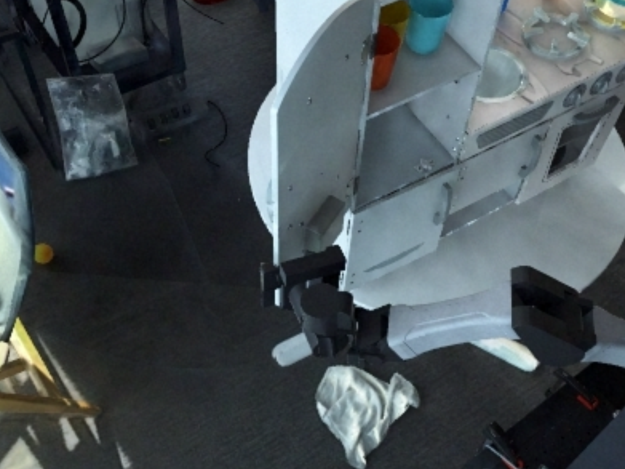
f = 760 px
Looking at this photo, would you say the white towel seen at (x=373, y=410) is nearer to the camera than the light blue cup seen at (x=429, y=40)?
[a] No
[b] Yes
[a]
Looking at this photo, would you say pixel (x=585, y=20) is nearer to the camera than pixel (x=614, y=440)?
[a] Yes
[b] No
[b]
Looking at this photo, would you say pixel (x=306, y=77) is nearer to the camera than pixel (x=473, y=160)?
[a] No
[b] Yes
[b]
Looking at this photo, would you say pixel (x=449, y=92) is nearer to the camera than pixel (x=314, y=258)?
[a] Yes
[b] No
[b]
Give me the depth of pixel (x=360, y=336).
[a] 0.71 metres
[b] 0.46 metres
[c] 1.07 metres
[c]
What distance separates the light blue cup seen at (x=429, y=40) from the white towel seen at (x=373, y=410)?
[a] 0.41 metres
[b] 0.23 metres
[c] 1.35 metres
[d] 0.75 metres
[c]
